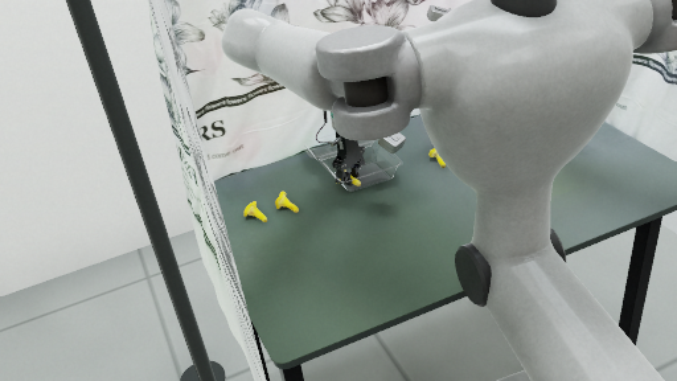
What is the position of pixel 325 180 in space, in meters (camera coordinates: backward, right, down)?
(-1.555, -0.029, -0.023)

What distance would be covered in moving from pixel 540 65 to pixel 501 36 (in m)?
0.058

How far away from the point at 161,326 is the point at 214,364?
0.954 feet

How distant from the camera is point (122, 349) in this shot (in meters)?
2.205

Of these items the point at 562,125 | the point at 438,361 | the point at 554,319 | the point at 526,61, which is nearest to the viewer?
the point at 526,61

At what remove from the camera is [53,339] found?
2.281 meters

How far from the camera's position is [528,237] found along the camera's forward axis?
100.7 cm

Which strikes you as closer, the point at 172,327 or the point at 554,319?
the point at 554,319

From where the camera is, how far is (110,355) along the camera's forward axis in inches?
86.30

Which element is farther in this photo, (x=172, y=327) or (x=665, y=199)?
(x=172, y=327)

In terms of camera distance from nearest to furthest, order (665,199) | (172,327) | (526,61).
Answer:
(526,61)
(665,199)
(172,327)

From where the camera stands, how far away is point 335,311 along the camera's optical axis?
1.208 metres

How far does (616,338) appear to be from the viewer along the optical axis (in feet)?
3.040

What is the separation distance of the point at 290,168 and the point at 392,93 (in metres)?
0.819

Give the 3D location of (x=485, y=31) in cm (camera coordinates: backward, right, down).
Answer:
(-81.7, 17.9, -19.4)

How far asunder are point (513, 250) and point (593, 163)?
0.581 m

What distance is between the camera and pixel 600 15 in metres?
0.843

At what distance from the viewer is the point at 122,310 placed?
236.1 centimetres

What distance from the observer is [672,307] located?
6.862 ft

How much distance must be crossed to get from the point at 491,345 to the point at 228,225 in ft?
3.290

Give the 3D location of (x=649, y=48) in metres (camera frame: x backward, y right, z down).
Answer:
(-0.922, 0.427, -0.195)

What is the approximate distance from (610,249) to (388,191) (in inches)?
47.42

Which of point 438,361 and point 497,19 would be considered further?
point 438,361
